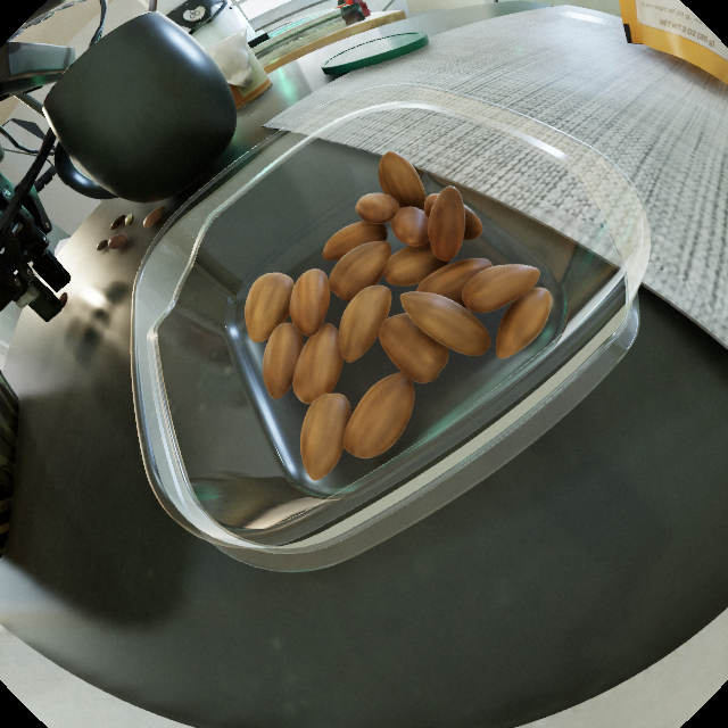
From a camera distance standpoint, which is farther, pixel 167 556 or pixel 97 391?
pixel 97 391

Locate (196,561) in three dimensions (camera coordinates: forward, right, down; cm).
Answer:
(7.0, -4.5, 5.3)

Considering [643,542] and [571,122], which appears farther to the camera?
[571,122]

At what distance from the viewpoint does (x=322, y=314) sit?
2.96 inches

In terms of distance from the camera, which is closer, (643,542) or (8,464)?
(643,542)

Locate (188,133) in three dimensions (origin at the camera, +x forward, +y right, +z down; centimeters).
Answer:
(12.6, -9.1, -11.9)

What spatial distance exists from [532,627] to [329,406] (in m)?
0.060

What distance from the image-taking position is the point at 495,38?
0.466 ft

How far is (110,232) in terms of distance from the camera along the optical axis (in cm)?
21.2

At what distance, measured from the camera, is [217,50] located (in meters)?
0.161

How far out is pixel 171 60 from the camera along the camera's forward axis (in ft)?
0.307

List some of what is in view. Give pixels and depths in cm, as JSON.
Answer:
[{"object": "almond", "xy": [274, 358], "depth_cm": 7.4}, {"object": "dark cup", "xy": [129, 141], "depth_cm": 10.8}]

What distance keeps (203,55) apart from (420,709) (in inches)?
10.51

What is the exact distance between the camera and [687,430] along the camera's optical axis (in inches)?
1.75

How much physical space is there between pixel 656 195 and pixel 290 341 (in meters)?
0.115

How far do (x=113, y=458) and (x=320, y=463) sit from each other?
0.096 metres

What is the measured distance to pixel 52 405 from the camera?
13.9 centimetres

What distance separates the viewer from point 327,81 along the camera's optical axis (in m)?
0.179
